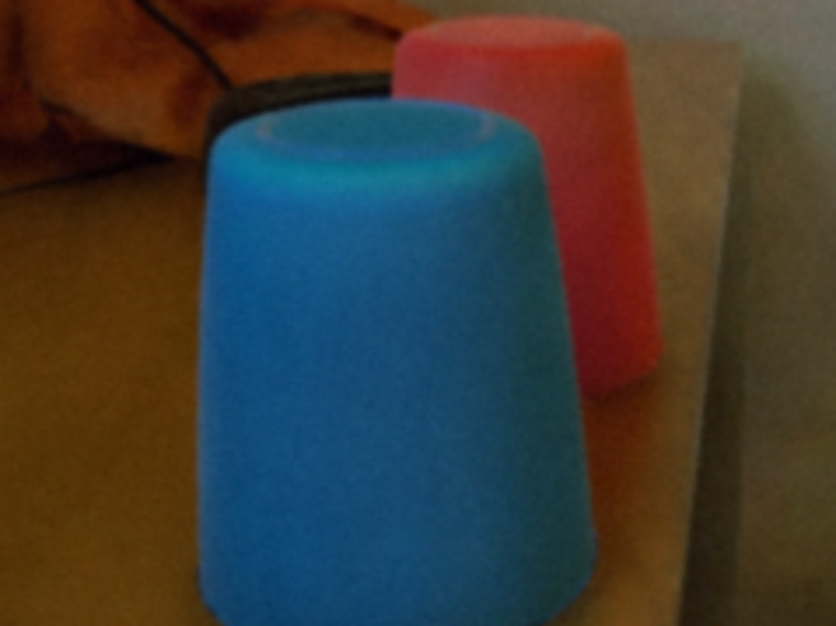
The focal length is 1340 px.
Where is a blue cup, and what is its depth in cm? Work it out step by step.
Location: (362, 358)
Opposite edges: (200, 382), (577, 382)
Span in the image = 577 − 200 = 377 px
Real span ≈ 6.4 cm
Depth = focal length × real span ÷ span in the image = 1340 × 6.4 ÷ 377 = 22.7 cm
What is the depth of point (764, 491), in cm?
97.5
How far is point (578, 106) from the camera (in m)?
0.308
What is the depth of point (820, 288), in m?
0.914
